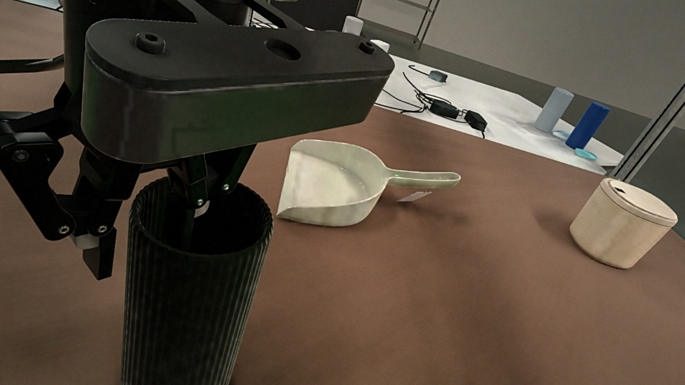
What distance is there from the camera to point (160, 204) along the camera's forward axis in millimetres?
311

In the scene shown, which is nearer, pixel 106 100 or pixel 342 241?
pixel 106 100

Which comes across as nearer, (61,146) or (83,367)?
(61,146)

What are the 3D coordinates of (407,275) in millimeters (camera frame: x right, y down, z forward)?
(95, 122, 614)

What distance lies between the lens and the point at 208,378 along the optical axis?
0.33 metres

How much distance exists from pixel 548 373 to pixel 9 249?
2.128 ft

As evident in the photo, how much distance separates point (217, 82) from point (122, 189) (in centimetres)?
12.2

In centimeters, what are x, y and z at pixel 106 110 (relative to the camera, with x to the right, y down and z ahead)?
(-6.1, -2.1, 10.8)

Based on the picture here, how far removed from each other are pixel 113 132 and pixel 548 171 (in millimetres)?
1253

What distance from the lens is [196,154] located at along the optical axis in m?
0.13

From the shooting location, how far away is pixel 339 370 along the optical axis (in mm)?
449

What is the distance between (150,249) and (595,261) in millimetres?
854

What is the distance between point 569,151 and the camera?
1437 millimetres

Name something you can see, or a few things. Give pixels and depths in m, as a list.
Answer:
- dustpan (324, 189): 0.734 m
- small beige bin (618, 206): 0.781 m

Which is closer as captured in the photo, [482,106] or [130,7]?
[130,7]

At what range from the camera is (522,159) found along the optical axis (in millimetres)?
1201

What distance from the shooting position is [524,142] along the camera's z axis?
53.38 inches

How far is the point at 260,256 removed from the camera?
288 mm
